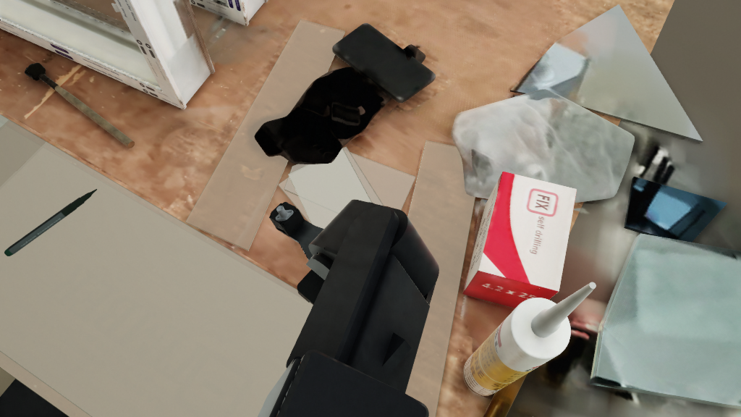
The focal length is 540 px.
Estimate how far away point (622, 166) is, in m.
0.728
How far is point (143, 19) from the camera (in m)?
0.620
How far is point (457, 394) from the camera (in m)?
0.606
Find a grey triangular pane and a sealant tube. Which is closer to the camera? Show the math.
Grey triangular pane: pixel (577, 68), depth: about 81.1 cm
Sealant tube: pixel (489, 370), depth: about 50.6 cm
Comparison: 50.6 < 81.1
Closer to the camera: sealant tube
